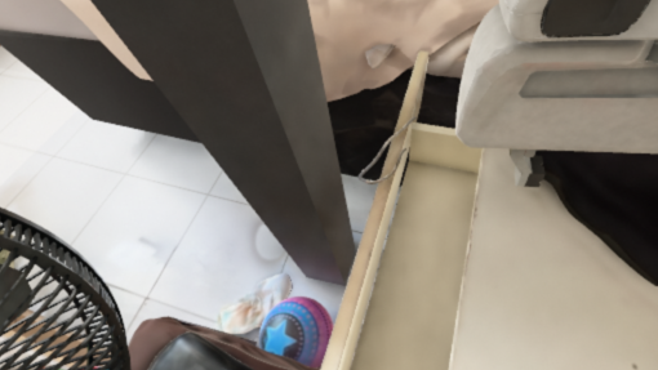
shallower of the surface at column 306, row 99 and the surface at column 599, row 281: The surface at column 599, row 281
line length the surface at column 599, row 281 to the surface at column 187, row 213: 51.2in
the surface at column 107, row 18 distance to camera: 11.6in
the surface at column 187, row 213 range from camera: 50.3in
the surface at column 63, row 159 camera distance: 60.4in
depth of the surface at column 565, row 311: 9.5in
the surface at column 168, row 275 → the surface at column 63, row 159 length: 35.0in
